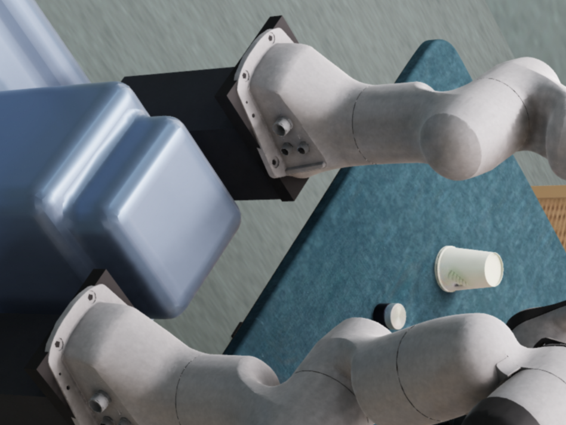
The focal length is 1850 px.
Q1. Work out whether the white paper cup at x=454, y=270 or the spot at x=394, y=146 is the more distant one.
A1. The white paper cup at x=454, y=270

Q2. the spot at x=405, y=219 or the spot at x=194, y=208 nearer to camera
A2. The spot at x=194, y=208

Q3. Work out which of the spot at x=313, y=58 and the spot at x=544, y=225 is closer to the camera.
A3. The spot at x=313, y=58

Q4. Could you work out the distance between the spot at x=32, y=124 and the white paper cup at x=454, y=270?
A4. 0.77 m

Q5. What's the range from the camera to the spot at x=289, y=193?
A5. 2.64 m

